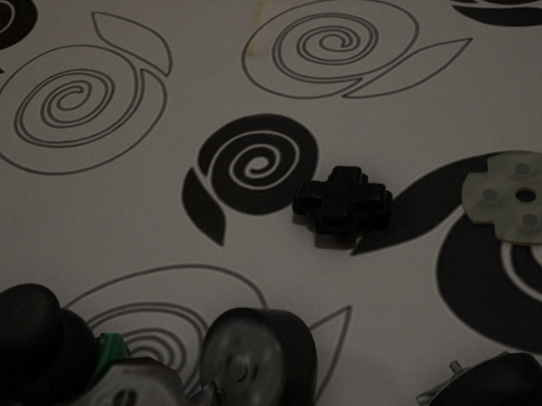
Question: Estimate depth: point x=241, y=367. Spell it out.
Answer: Seventeen centimetres.

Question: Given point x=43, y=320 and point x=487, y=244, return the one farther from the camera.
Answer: Point x=487, y=244.

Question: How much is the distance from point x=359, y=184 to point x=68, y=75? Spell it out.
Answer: Thirteen centimetres.

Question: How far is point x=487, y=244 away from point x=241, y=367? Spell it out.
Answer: Eight centimetres.

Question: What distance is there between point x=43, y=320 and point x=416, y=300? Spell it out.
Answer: Nine centimetres.

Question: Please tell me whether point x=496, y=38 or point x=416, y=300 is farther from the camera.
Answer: Point x=496, y=38.

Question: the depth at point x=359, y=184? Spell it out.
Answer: Twenty-two centimetres.

